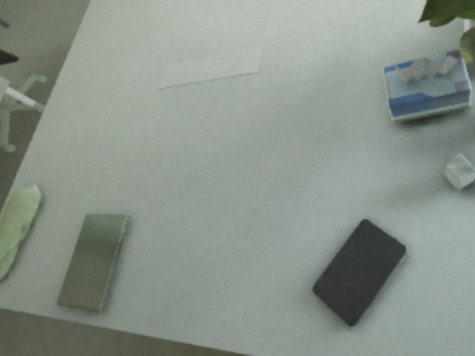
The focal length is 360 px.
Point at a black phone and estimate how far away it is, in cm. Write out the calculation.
Pixel: (351, 282)
Edge pixels: (331, 309), (386, 232)
Size in the image = sqrt((386 - 331)^2 + (309 - 232)^2) = 95 px
Actual size: about 14.3 cm
Distance = focal length * actual size / size in the image = 360 * 14.3 / 95 = 54.2 cm
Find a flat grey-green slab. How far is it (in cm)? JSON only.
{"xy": [99, 252], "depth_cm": 76.8}
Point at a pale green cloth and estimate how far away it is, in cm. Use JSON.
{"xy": [18, 219], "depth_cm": 90.0}
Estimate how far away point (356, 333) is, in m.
0.526
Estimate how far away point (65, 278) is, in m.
0.776
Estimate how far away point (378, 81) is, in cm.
68.3
